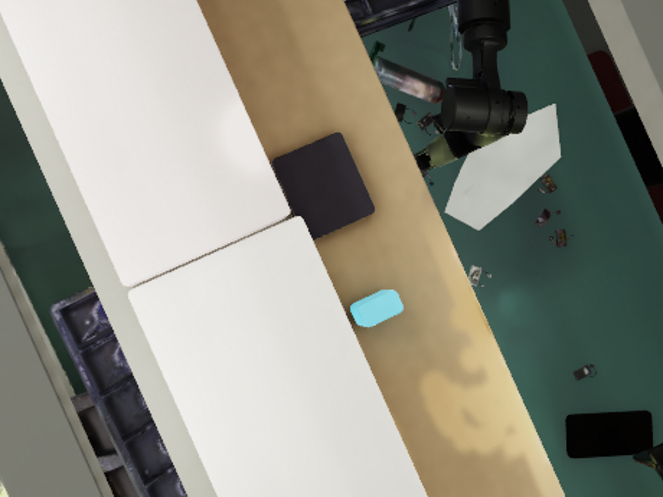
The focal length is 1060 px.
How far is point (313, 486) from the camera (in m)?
1.129
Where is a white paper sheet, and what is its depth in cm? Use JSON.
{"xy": [503, 167], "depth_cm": 183.7}
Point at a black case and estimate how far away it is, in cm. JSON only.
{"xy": [307, 173], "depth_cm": 120.7}
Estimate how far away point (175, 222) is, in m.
1.114
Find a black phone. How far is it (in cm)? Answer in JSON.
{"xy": [588, 432], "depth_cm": 181.8}
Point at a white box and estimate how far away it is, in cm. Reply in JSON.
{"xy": [92, 22], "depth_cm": 111.6}
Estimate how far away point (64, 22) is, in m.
1.110
